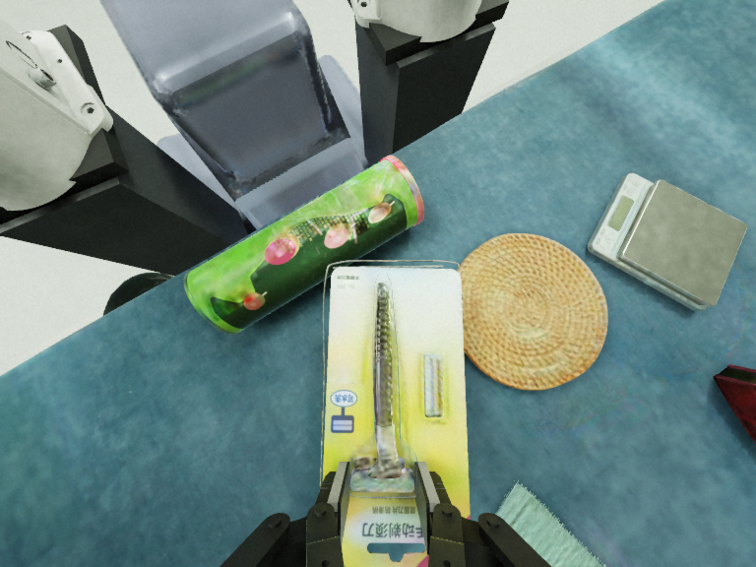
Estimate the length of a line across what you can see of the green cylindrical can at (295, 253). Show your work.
True size ≈ 20.4 cm
Edge pixels: (197, 311), (416, 184)
Size in pixels = √((416 − 197)² + (311 − 184)²) = 253 px
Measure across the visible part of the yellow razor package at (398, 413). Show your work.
True size ≈ 9.6 cm
Edge pixels: (322, 413), (466, 413)
Size in pixels = 466 − 322 = 144 px
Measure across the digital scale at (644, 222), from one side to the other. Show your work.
True size ≈ 10.6 cm
Edge pixels: (646, 284), (692, 195)
Size in pixels = √((692 − 646)² + (284 − 195)²) = 100 px
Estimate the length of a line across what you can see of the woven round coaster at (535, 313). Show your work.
True size ≈ 15.8 cm
Edge pixels: (531, 234), (538, 390)
Size in pixels = √((538 − 531)² + (390 − 234)²) = 156 px
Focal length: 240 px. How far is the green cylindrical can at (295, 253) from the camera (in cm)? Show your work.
Distance from the camera = focal length × true size ÷ size in pixels = 240 × 20.4 ÷ 253 = 19.4 cm
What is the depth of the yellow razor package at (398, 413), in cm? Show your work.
Distance from the camera = focal length × true size ÷ size in pixels = 240 × 9.6 ÷ 144 = 16.0 cm
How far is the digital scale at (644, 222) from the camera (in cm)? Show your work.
Distance from the camera = focal length × true size ÷ size in pixels = 240 × 10.6 ÷ 100 = 25.4 cm
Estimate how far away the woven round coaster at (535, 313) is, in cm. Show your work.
Distance from the camera = focal length × true size ÷ size in pixels = 240 × 15.8 ÷ 156 = 24.3 cm
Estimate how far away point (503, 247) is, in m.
0.26
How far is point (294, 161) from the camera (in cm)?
44.8
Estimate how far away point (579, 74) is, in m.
0.30
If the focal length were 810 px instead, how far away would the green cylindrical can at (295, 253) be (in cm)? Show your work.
Distance from the camera = focal length × true size ÷ size in pixels = 810 × 20.4 ÷ 253 = 65.3 cm
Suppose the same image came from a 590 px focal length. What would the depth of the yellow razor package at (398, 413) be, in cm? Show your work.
Distance from the camera = focal length × true size ÷ size in pixels = 590 × 9.6 ÷ 144 = 39.3 cm
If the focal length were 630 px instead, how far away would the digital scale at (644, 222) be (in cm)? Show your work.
Distance from the camera = focal length × true size ÷ size in pixels = 630 × 10.6 ÷ 100 = 66.8 cm
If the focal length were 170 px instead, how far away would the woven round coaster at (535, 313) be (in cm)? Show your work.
Distance from the camera = focal length × true size ÷ size in pixels = 170 × 15.8 ÷ 156 = 17.2 cm
